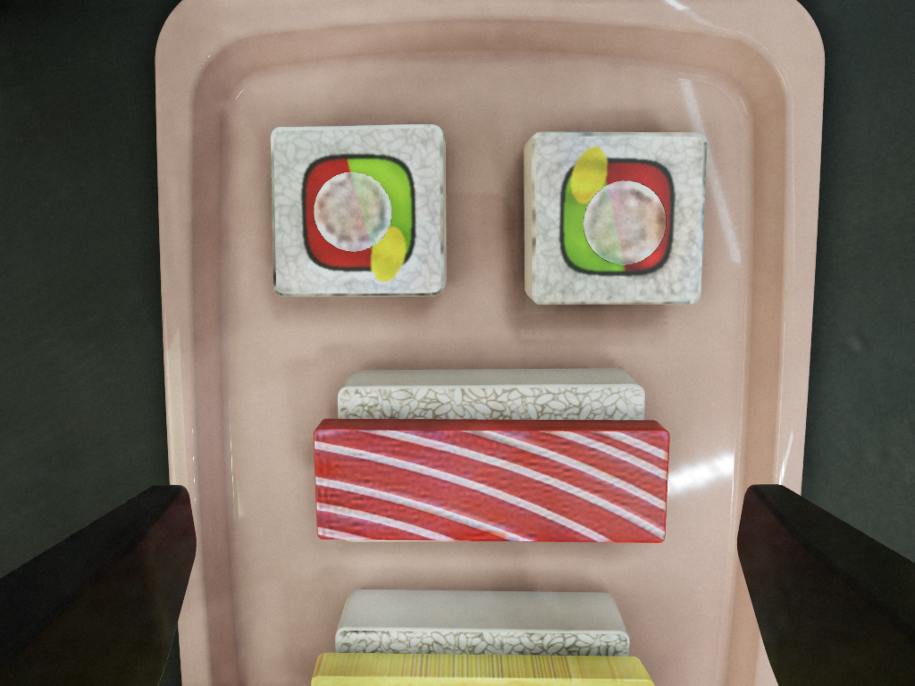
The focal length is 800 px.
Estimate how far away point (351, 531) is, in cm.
17.3
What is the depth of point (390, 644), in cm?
18.8
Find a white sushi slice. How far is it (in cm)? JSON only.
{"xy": [348, 223], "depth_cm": 17.3}
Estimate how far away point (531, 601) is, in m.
0.201
